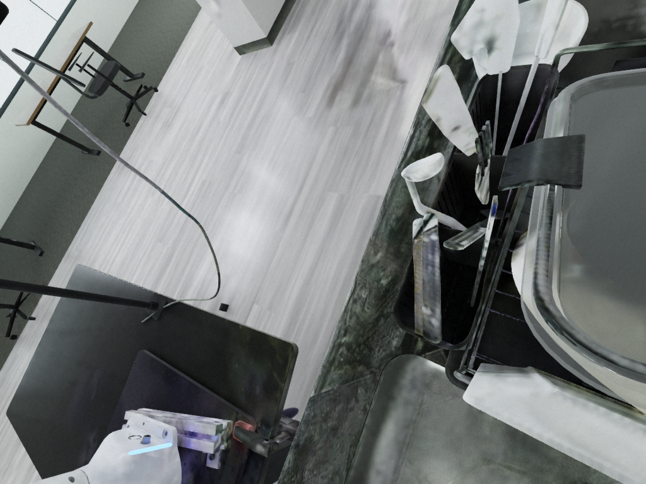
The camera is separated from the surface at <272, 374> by 0.573 m.
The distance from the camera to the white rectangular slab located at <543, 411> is 0.120 m.
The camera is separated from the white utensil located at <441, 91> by 0.152 m.
